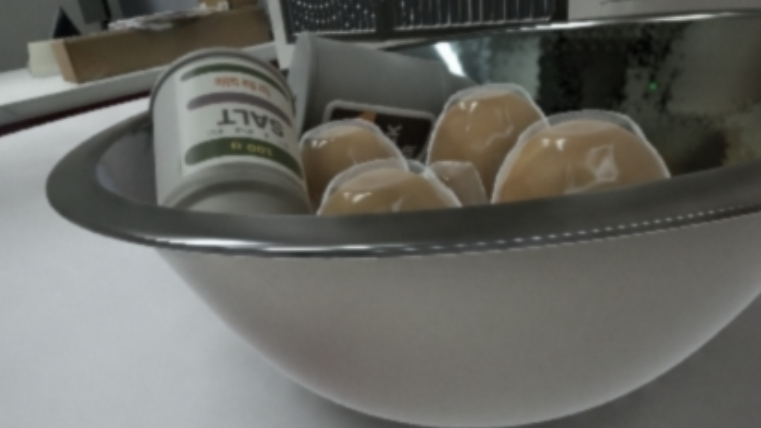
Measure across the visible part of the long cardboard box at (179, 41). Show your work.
Physical size ≈ 46.2 cm
Opposite edges: (57, 64), (268, 26)
Size in pixels = √((268 − 57)² + (64 − 26)²) = 214 px
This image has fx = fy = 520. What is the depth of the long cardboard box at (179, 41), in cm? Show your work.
Distance from the camera = focal length × physical size ÷ size in pixels = 520 × 46.2 ÷ 214 = 112.3 cm
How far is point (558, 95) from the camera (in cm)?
19.6
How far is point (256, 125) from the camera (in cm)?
13.0
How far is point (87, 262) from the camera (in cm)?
25.5
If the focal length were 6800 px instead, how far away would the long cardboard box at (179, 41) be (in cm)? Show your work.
Distance from the camera = focal length × physical size ÷ size in pixels = 6800 × 46.2 ÷ 214 = 1468.0 cm
